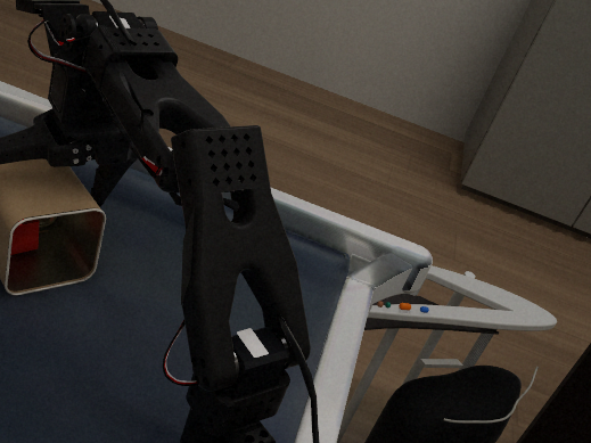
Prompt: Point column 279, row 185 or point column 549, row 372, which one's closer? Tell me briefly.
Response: Point column 549, row 372 is closer.

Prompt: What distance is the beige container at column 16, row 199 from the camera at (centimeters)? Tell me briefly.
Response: 52 cm or so.

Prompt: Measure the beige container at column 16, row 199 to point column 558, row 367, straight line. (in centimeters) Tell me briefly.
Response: Around 169 cm.

